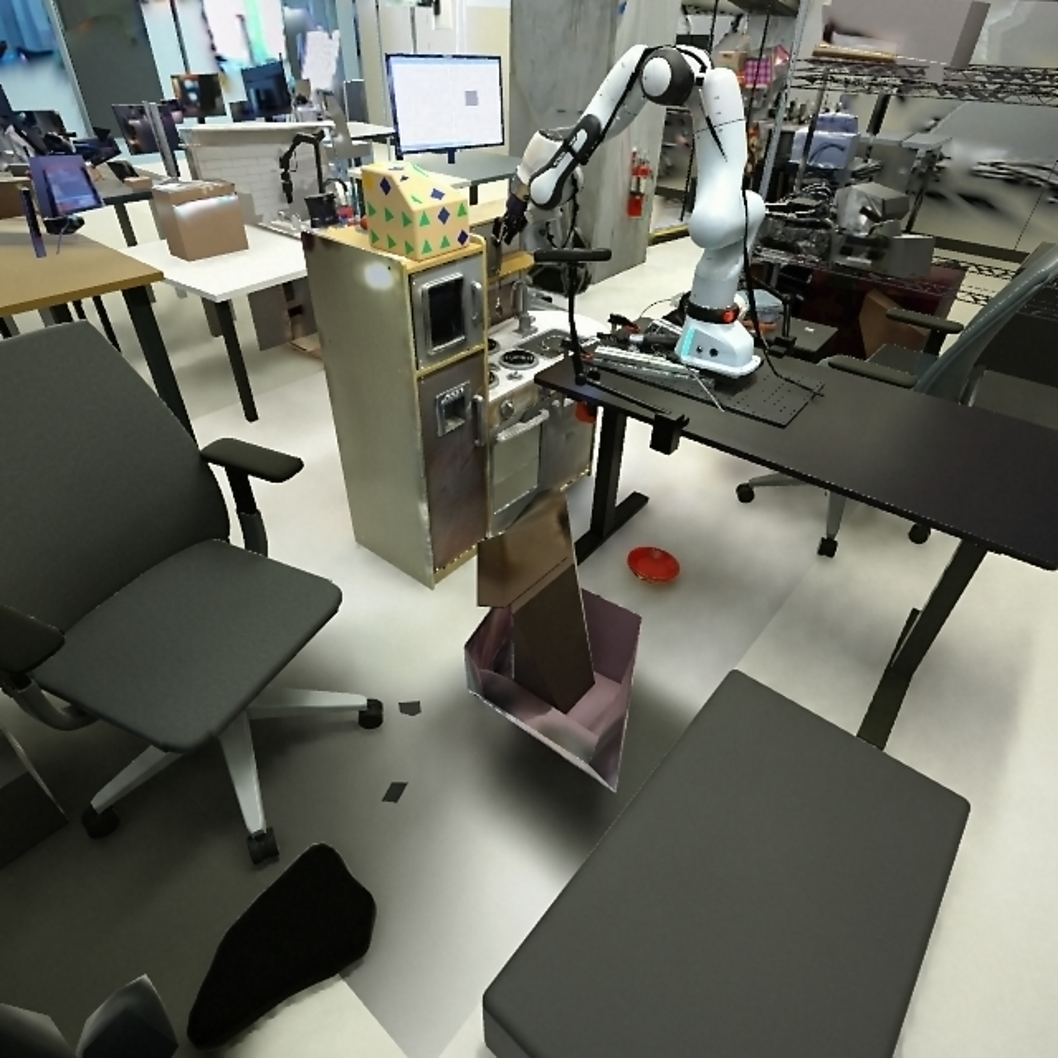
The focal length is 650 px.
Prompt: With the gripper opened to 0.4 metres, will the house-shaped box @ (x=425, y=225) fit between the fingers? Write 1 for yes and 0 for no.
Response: 1

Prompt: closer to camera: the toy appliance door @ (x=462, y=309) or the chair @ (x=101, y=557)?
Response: The chair is closer.

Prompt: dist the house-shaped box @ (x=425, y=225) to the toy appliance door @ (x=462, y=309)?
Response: About 0.24 metres.

